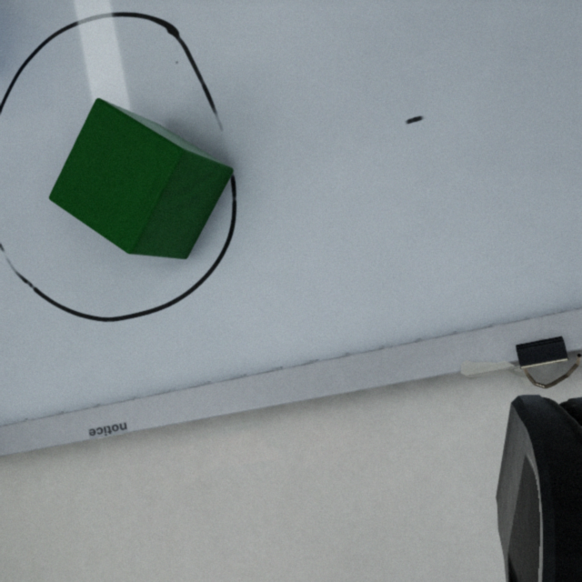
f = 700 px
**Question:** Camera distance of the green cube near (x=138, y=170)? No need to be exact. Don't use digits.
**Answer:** Twenty-eight centimetres

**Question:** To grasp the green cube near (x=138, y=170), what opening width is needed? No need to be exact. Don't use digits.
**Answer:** Seven centimetres

